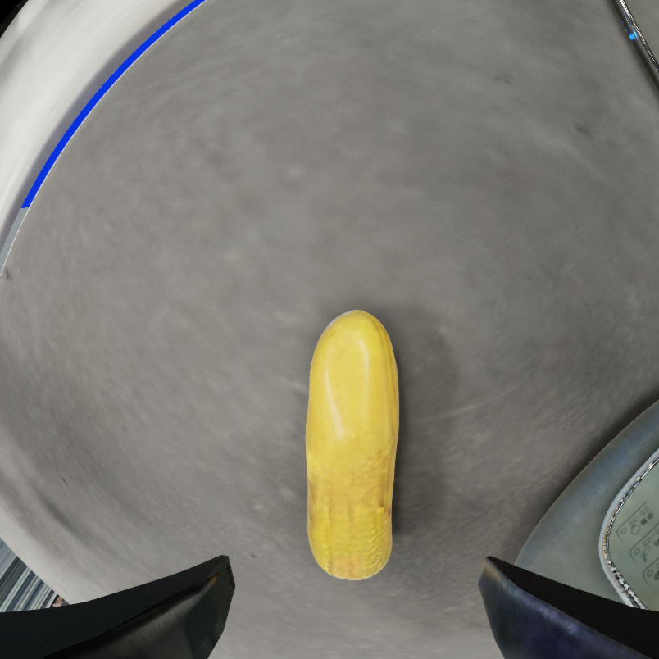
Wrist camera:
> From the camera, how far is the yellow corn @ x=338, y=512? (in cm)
11.3 cm.
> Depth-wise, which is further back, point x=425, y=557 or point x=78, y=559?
Point x=78, y=559.
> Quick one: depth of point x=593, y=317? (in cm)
11.9 cm.
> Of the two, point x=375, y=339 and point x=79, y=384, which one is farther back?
Point x=79, y=384.
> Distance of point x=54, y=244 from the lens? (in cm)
13.2 cm.
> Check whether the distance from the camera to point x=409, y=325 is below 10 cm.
No.
